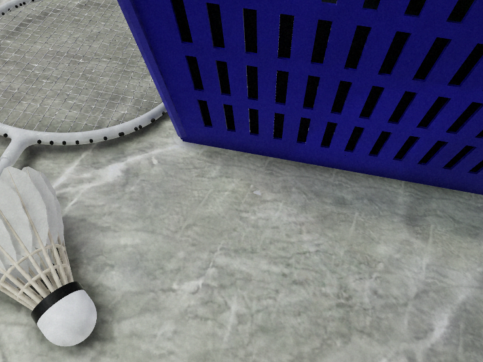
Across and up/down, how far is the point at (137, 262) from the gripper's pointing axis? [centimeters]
left by 2.7 cm / down by 5.1 cm
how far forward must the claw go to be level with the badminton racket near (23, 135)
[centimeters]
18.6 cm
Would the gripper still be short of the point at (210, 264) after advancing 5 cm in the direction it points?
yes
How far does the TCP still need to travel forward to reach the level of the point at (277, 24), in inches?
5.3 in
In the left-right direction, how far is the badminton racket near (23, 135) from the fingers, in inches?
left by 4.4 in
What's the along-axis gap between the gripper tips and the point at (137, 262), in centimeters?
11.7 cm
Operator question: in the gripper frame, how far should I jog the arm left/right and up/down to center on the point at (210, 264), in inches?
right by 0.6 in / down by 2.1 in
